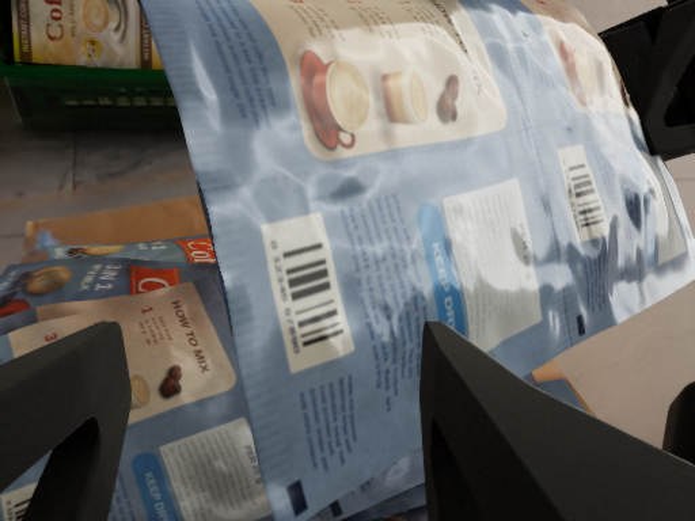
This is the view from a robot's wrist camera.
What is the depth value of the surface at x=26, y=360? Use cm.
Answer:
8.8 centimetres
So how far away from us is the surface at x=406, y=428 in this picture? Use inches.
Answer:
7.4 inches
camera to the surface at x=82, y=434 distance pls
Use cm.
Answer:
10.1 centimetres
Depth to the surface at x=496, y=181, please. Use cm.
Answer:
22.2 centimetres
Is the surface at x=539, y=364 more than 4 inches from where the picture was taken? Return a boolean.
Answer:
true
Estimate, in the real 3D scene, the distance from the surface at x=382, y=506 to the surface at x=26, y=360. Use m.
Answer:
0.259 metres
